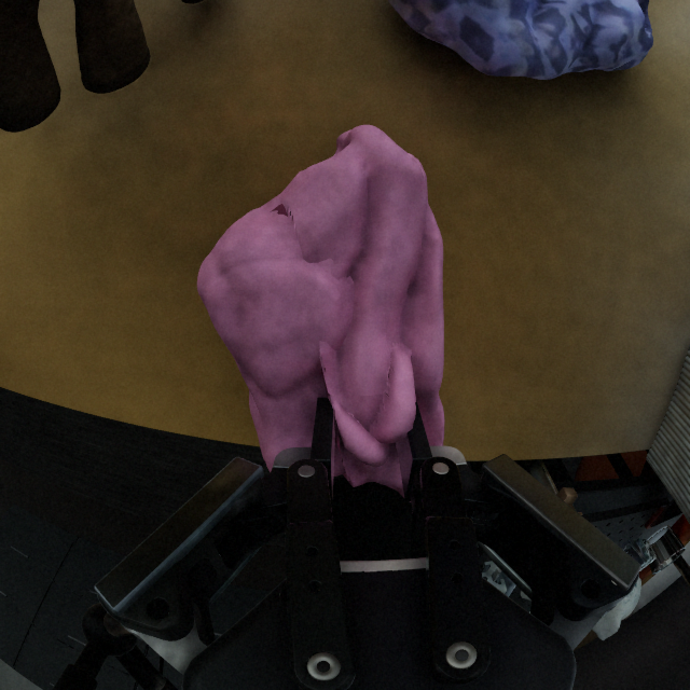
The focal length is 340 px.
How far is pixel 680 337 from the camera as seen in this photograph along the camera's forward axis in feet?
0.630

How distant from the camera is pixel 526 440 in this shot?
9.18 inches

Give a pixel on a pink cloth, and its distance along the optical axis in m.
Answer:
[307, 290], 0.107 m

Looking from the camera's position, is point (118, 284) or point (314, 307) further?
point (118, 284)

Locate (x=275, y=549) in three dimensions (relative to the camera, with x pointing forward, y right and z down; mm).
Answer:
(1565, -373, 1097)

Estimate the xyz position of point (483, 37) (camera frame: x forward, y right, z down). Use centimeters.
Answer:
(9.8, 6.2, -13.8)

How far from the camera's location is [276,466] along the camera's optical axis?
0.103m

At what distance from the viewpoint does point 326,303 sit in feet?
0.356

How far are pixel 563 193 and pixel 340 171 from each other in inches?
5.69

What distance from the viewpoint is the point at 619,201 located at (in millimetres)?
152

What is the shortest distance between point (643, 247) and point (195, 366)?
31.8 centimetres

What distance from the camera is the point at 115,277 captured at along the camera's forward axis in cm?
18.0

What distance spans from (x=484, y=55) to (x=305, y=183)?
10.8cm

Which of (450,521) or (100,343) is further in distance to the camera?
(100,343)

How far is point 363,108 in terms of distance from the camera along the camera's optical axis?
14.1 centimetres

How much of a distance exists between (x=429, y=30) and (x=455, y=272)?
130 millimetres

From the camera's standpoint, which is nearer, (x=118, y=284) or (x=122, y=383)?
(x=118, y=284)

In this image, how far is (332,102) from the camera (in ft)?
0.460
